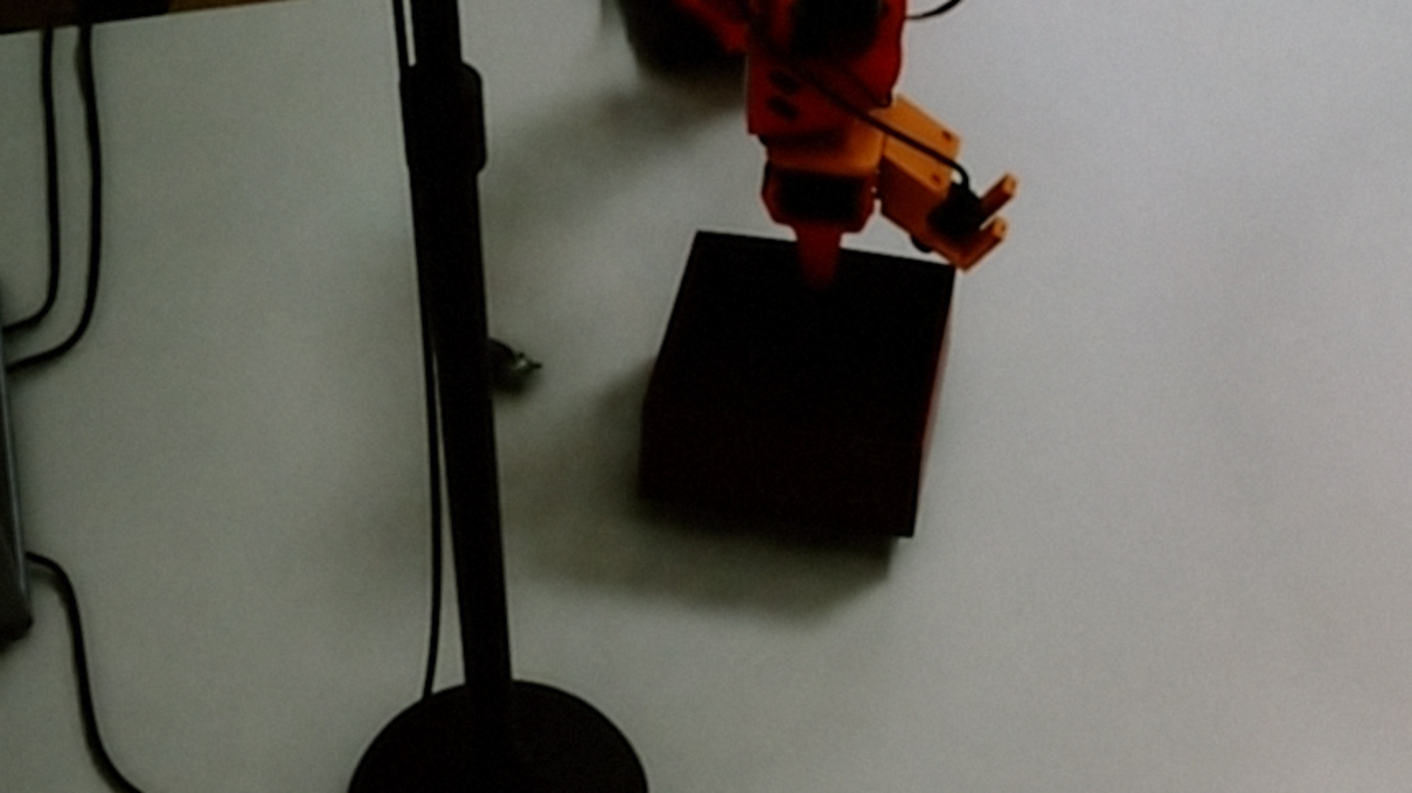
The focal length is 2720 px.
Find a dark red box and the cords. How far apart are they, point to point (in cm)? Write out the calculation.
Dark red box: at (866, 380), depth ≈ 122.3 cm
Cords: at (32, 320), depth ≈ 124.1 cm
Gap in the image plane ≈ 38.2 cm
Depth gap = 124.1 − 122.3 = 1.8 cm
Straight-line distance = √(gap in the image plane² + depth gap²) = √(38.2² + 1.8²) = 38.2 cm
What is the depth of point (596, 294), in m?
1.279
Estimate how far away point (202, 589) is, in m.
1.150
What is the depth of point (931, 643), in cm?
115.0
